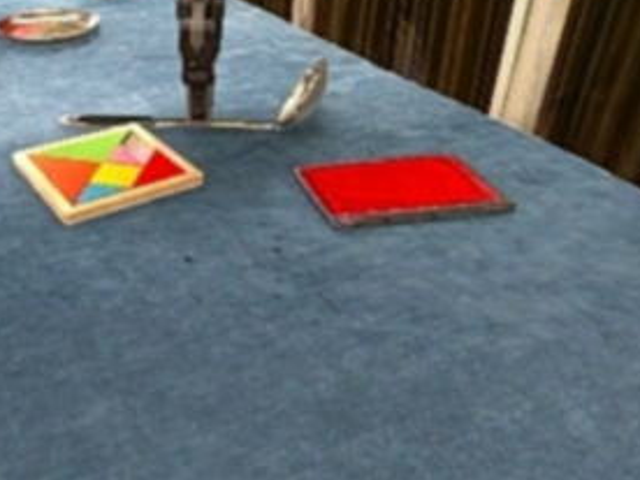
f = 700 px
Which of these two is further from the camera: the red case at pixel (353,182), the silver metal plate at pixel (40,31)? Answer: silver metal plate
Is the spot at (26,112) farther from the camera than the spot at (226,318), or is it the other way around? Answer: spot at (26,112)
Seen from the camera, which is farther off, the tangram board at pixel (137,140) or the spot at (96,277)? Answer: tangram board at pixel (137,140)
Tell me how far into the scene the metal ladle at pixel (311,77) sits, measured from the camera. (in inches) Just the number. Answer: 25.6
Which one's further back, the spot at (527,246) or the spot at (564,464)? Answer: spot at (527,246)
